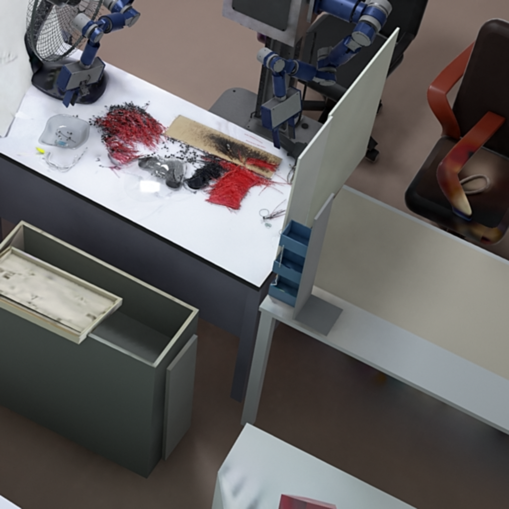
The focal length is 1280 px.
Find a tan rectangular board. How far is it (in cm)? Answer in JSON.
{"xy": [212, 137], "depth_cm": 449.0}
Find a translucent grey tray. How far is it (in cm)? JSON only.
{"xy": [64, 120], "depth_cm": 445.6}
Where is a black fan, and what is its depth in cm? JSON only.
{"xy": [48, 66], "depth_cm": 455.6}
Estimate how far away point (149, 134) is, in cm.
446.4
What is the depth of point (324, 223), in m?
3.80
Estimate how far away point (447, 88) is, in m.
4.88
